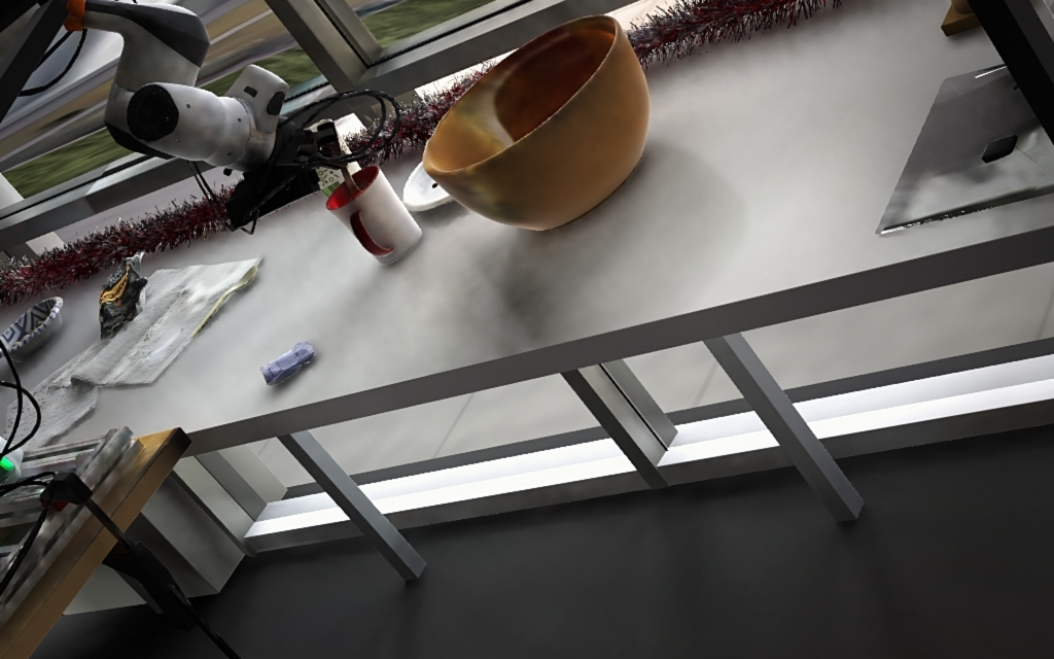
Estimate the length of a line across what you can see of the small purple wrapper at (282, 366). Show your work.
Real span ≈ 7.3 cm
Edge pixels: (265, 378), (312, 348)
Span in pixels = √((312 - 265)² + (378 - 348)²) = 56 px
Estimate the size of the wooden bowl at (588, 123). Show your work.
Real span ≈ 27.0 cm
Edge pixels: (463, 205), (638, 60)
Span in pixels = √((638 - 463)² + (205 - 60)²) = 227 px
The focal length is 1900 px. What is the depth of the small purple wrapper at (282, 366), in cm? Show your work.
Distance from the camera = focal length · real span / span in pixels = 1900 · 7.3 / 56 = 247.7 cm
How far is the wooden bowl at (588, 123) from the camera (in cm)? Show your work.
Distance from the camera = focal length · real span / span in pixels = 1900 · 27.0 / 227 = 226.0 cm
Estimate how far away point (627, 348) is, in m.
2.04
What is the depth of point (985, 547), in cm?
284.0
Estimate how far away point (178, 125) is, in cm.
225.4
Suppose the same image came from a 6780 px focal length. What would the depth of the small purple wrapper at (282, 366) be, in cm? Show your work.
Distance from the camera = focal length · real span / span in pixels = 6780 · 7.3 / 56 = 883.8 cm
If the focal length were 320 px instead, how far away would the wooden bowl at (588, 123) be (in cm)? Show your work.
Distance from the camera = focal length · real span / span in pixels = 320 · 27.0 / 227 = 38.1 cm
